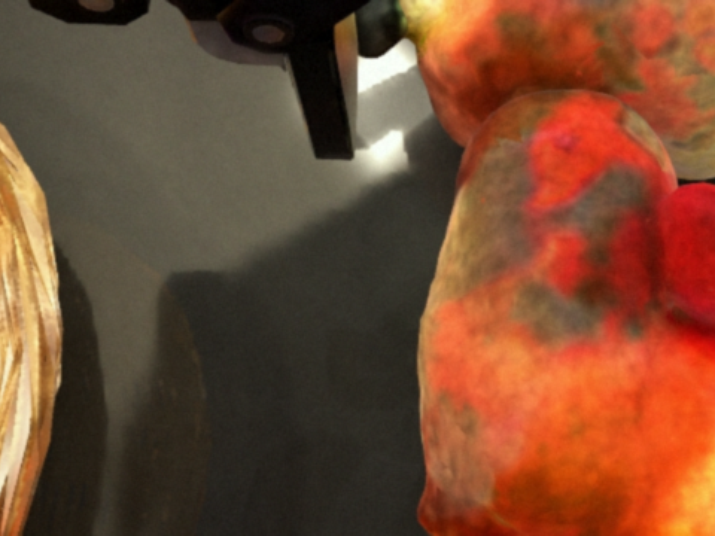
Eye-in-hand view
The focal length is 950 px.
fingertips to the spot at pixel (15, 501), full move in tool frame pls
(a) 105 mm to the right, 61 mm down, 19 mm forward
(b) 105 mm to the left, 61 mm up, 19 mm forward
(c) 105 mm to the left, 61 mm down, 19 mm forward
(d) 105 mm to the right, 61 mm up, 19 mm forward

(c) 105 mm to the left, 61 mm down, 19 mm forward

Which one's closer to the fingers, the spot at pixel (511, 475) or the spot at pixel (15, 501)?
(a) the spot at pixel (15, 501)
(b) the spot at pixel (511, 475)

(b) the spot at pixel (511, 475)

